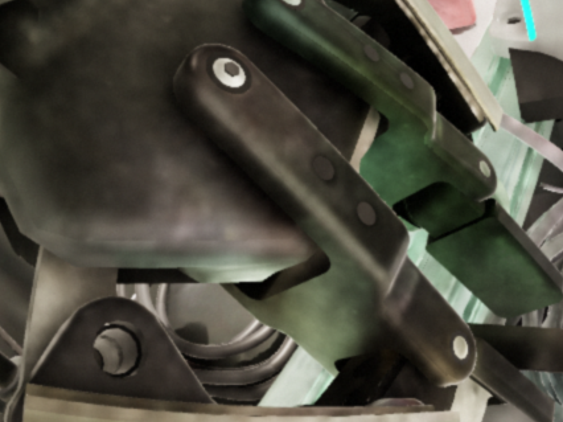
between pixel x=468, y=279 and pixel x=283, y=363 which is further from camera Answer: pixel x=283, y=363
Which of these two is further from the camera: pixel x=250, y=385, pixel x=391, y=224? Answer: pixel x=250, y=385
What is the direct line distance between pixel x=391, y=224 and pixel x=107, y=214? (Unit: centimetres) Digits only. Answer: 4.0
